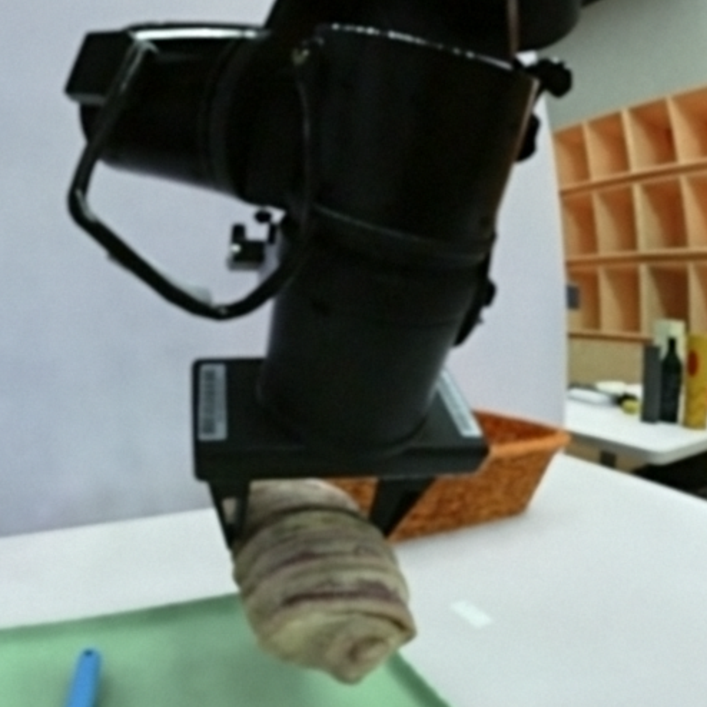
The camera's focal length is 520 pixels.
> Give the depth of the yellow cylinder at x=700, y=389 relative to the camera.
about 924 mm
> How much more depth does the surface at x=110, y=401 have than the brown striped bread at x=321, y=571?
about 329 mm
> Need to know the nearer one: the surface at x=221, y=511 or the surface at x=400, y=229.
the surface at x=400, y=229
